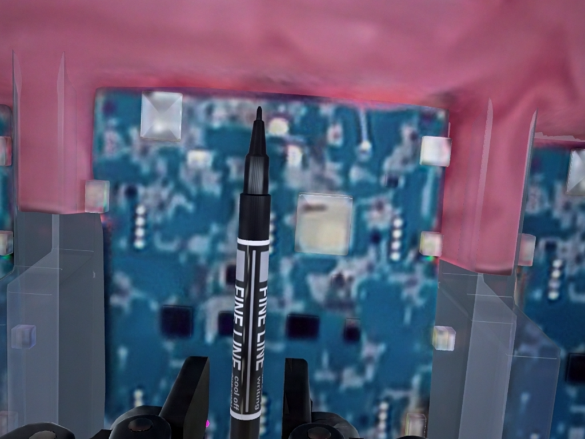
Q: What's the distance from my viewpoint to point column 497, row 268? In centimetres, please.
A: The depth is 16.1 cm.
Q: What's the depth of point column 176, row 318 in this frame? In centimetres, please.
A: Estimated at 17.2 cm.
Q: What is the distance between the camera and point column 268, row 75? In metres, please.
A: About 0.157 m.
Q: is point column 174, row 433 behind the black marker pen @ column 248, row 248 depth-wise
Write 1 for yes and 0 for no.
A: 0
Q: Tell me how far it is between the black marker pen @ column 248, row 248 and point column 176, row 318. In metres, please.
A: Roughly 0.035 m in a straight line.
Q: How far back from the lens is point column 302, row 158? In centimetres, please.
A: Somewhere near 16.7 cm.
